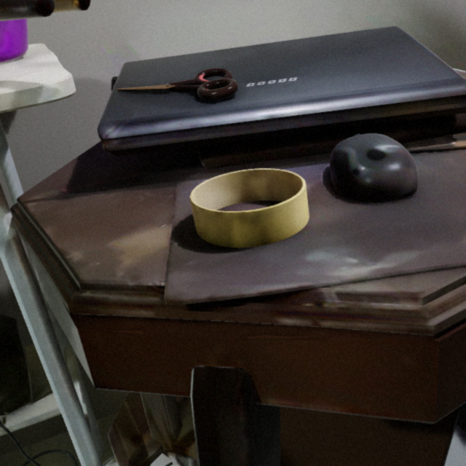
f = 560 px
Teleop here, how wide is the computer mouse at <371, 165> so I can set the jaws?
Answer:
6.9 centimeters
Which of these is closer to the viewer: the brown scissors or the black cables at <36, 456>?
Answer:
the brown scissors
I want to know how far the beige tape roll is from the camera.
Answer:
44.0 centimeters
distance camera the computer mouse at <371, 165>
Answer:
41.2 centimeters
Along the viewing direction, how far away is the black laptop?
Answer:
56.4 centimeters
